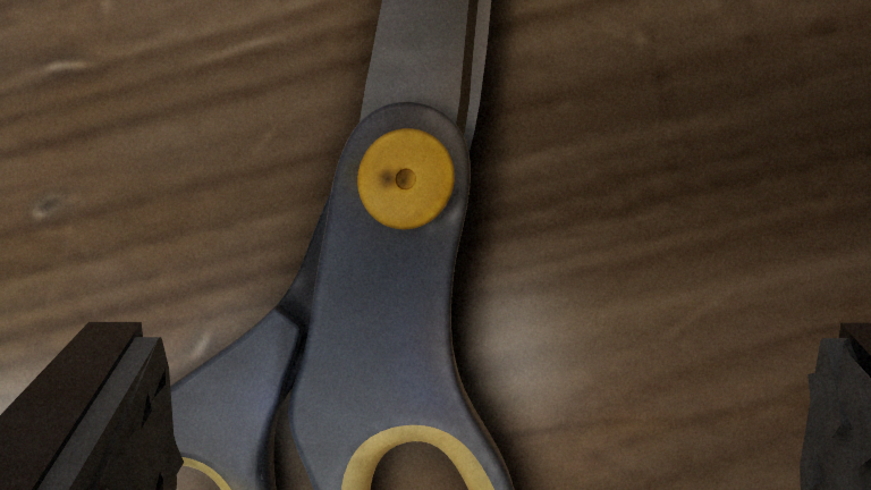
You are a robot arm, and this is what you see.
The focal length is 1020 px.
Relative to the end effector, the grey scissors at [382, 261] falls on the left.
The alignment correction needed for the point at [289, 58] in the tool frame is 3.0 centimeters left and 1.3 centimeters up.
Laterally, the point at [685, 248] lies away from the gripper tips by 3.9 centimeters right.
In camera coordinates, the grey scissors have a depth of 16.7 centimeters.
Ignoring sideways offset, the point at [685, 248] is ahead of the fingertips along the approach axis by 9.1 centimeters.
Measured along the approach axis, the fingertips are short of the point at [729, 328] by 8.7 centimeters.
